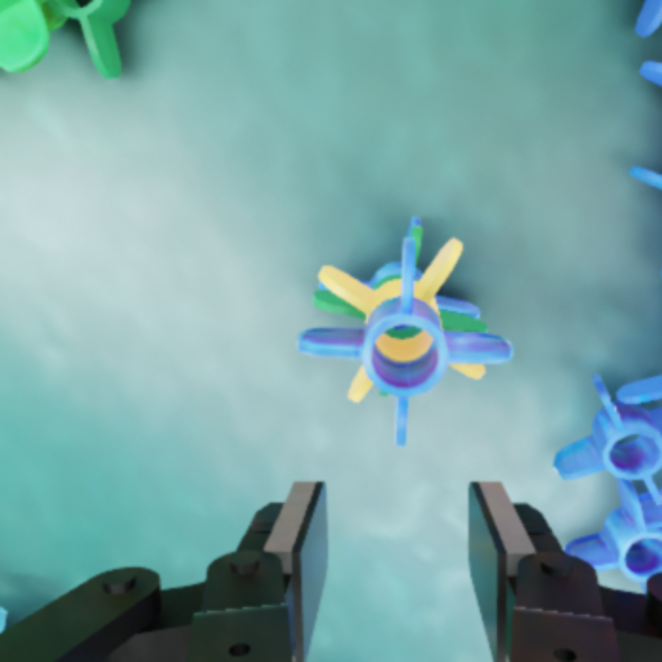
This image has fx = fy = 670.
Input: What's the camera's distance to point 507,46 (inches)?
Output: 8.5 inches
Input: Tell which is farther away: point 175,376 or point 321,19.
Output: point 175,376
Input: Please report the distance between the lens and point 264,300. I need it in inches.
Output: 9.8 inches
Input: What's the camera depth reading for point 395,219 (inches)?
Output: 9.3 inches
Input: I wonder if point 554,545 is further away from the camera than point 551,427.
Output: no
